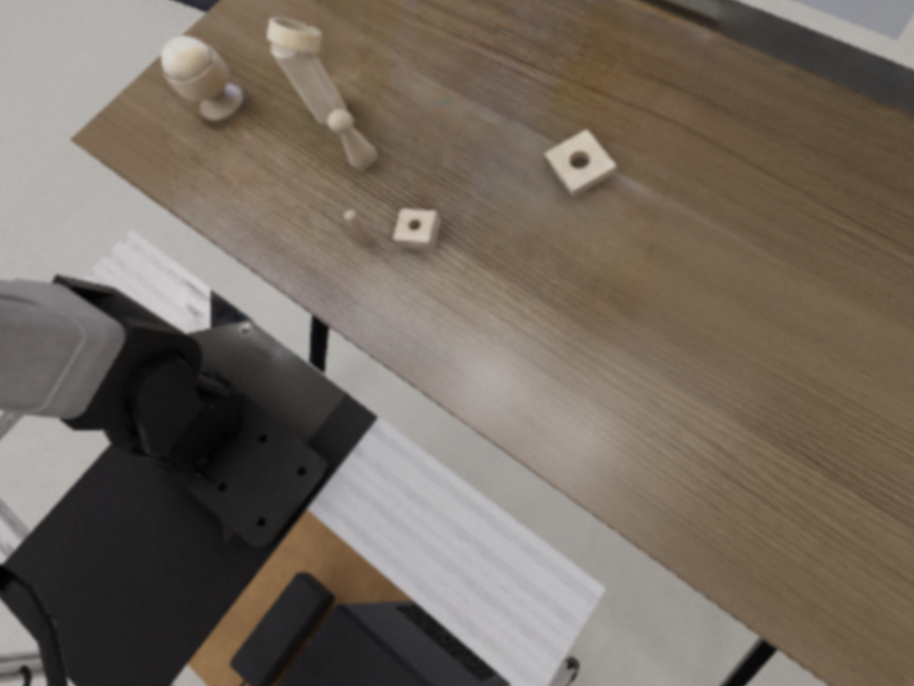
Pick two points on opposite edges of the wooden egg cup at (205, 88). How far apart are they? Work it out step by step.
Physical span ≈ 4.1 cm
Endpoints: (189, 99), (229, 72)
Apparent span = sqrt((229 - 189)^2 + (99 - 72)^2) = 48 px
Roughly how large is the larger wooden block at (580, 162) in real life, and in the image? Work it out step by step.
Physical span ≈ 4.3 cm
Endpoints: (558, 177), (601, 148)
Apparent span = sqrt((601 - 558)^2 + (177 - 148)^2) = 52 px
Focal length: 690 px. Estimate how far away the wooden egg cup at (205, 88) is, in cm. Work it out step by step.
Distance = focal length * physical span / apparent span = 690 * 4.1 / 48 = 58.9 cm
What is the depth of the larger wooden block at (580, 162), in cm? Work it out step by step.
Distance = focal length * physical span / apparent span = 690 * 4.3 / 52 = 57.1 cm
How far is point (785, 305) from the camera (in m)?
0.505
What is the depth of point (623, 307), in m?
0.519
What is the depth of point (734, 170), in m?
0.558
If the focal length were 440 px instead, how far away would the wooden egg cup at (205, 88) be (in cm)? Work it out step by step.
Distance = focal length * physical span / apparent span = 440 * 4.1 / 48 = 37.6 cm
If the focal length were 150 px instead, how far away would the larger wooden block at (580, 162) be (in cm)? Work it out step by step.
Distance = focal length * physical span / apparent span = 150 * 4.3 / 52 = 12.4 cm
